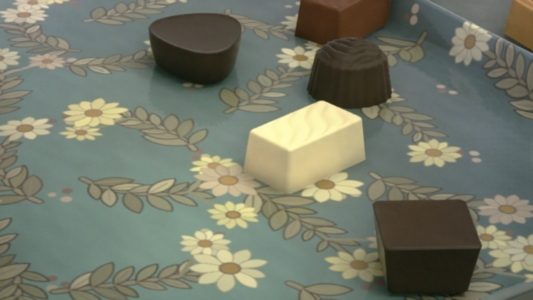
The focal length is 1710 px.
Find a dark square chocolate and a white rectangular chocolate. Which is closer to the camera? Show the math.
Dark square chocolate: at (440, 257), depth ≈ 46.6 cm
White rectangular chocolate: at (291, 144), depth ≈ 51.9 cm
Depths: 46.6 < 51.9
Answer: dark square chocolate
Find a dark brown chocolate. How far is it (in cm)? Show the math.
Pixel: (180, 48)
Opposite edges: (151, 48), (239, 48)
Size in pixels = 239 - 151 = 88 px
Real size ≈ 3.1 cm
Depth = focal length · real size / size in pixels = 1710 · 3.1 / 88 = 60.2 cm
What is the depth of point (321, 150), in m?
0.527
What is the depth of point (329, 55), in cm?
57.7
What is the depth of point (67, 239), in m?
0.493
